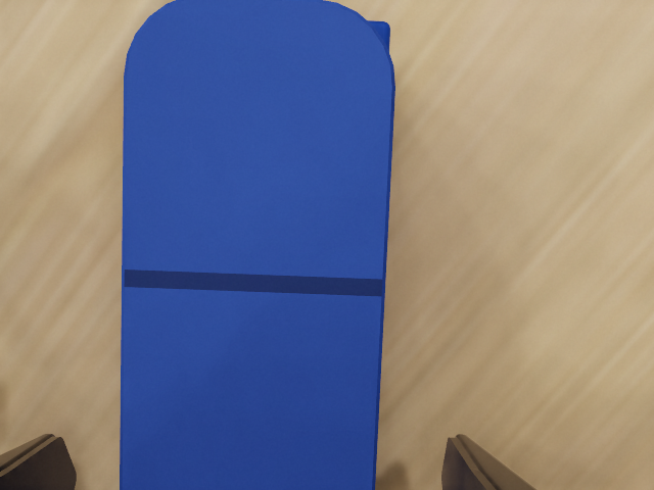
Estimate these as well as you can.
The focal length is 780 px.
the point at (309, 253) depth from viewpoint	8.4 cm
farther item, the point at (57, 139) vs the point at (227, 59)	The point at (57, 139)
the point at (436, 200) observed depth	14.2 cm
the point at (510, 78) distance to camera	13.9 cm
camera depth of the point at (15, 433)	14.5 cm
the point at (395, 245) distance from lens	14.3 cm
range the point at (395, 245) to the point at (309, 253)	6.0 cm
